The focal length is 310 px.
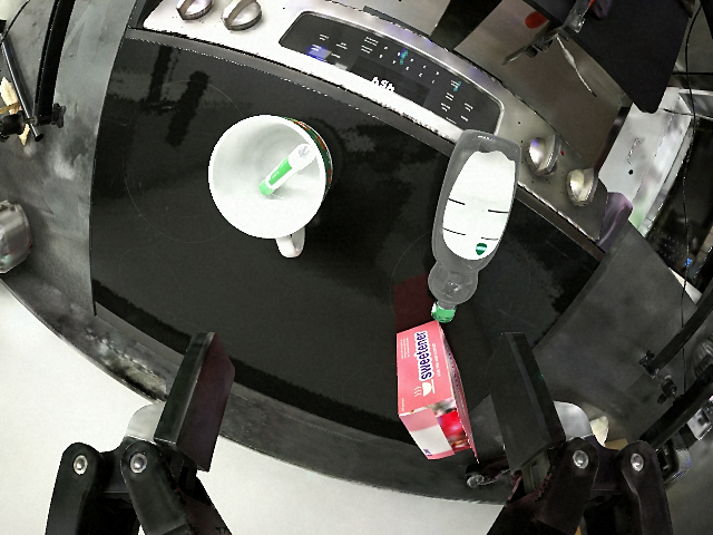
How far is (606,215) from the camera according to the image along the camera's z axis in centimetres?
37.0

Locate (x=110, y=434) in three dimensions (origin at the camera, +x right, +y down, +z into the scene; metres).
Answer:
(-0.433, 0.293, 0.373)

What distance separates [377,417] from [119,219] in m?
0.583

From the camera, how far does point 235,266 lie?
42.7cm

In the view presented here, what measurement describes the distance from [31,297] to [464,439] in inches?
35.46

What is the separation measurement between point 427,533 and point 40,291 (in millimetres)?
1013

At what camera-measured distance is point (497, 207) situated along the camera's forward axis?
0.308 m

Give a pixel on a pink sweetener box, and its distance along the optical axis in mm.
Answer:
[446,405], 312 mm

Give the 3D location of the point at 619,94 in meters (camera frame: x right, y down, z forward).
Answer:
(1.241, -0.816, 0.933)

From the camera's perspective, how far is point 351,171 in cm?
35.6

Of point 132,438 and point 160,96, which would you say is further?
point 160,96

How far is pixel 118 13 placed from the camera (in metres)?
0.254

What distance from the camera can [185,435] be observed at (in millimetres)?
60

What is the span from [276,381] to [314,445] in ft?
0.527

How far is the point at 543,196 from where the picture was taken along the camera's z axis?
0.344 meters

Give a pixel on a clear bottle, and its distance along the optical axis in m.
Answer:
(466, 181), 0.300 m

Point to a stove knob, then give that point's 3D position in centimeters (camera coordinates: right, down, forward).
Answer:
(547, 164), at (22.7, -12.2, 30.9)

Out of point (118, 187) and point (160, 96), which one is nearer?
point (160, 96)

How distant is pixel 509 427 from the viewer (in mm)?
74
